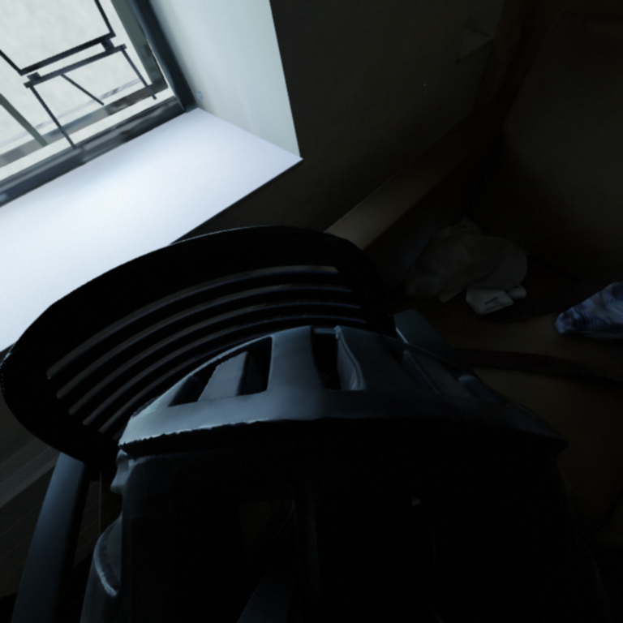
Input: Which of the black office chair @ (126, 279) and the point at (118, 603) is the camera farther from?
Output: the black office chair @ (126, 279)
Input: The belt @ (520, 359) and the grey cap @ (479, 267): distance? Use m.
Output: 0.216 m
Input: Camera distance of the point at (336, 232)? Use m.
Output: 0.551 m
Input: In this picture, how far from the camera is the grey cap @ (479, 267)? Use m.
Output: 0.623 m
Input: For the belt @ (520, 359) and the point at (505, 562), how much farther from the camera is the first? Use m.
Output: 0.496 m
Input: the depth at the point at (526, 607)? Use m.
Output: 0.066 m
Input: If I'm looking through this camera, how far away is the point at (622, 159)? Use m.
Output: 0.524 m
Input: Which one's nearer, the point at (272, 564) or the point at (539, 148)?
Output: the point at (272, 564)
